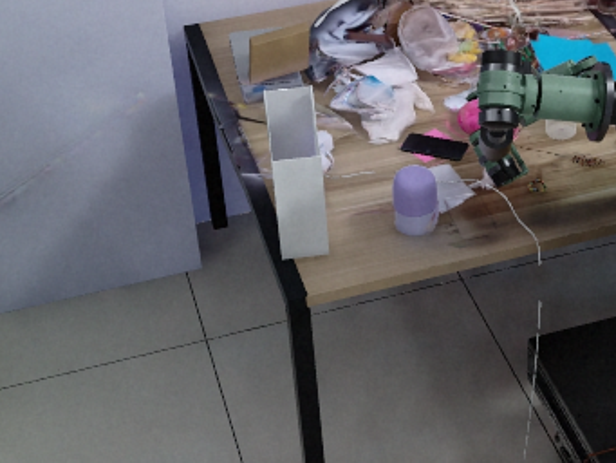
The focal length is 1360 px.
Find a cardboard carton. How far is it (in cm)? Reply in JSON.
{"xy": [266, 49], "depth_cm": 363.0}
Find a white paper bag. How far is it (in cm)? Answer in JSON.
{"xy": [300, 181], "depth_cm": 304.8}
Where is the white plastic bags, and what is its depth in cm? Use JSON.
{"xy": [380, 96], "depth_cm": 357.1}
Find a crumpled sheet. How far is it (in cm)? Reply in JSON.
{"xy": [335, 46], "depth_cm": 375.7}
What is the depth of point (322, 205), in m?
3.09
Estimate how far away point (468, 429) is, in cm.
369.4
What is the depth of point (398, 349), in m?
3.96
